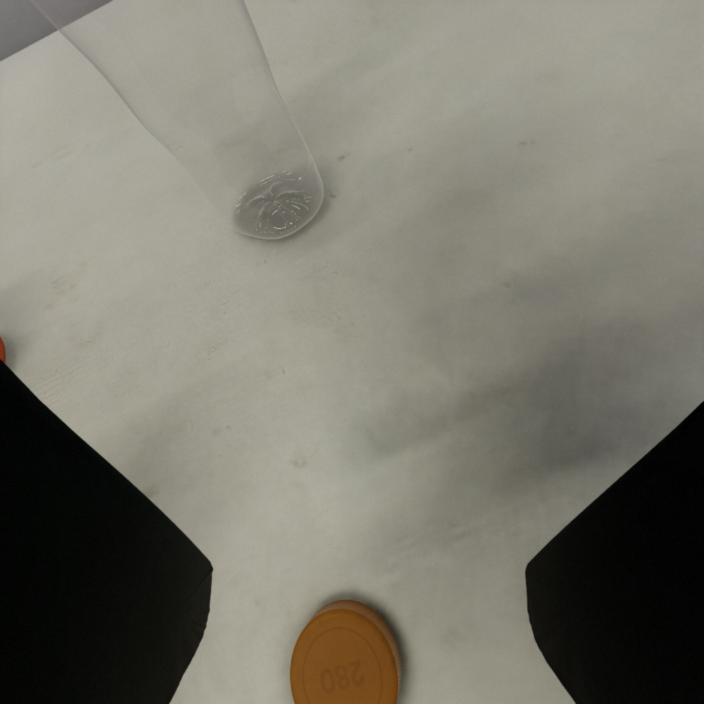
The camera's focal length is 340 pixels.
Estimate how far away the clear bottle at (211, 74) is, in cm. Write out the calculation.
True size ≈ 5.7 cm
Opposite edges: (147, 130), (257, 34)
Apparent size = √((257 - 147)² + (130 - 34)²) = 146 px
Distance = focal length × true size / apparent size = 340 × 5.7 / 146 = 13.3 cm
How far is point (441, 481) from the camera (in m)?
0.146
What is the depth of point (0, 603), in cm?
2.9
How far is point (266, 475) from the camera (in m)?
0.161
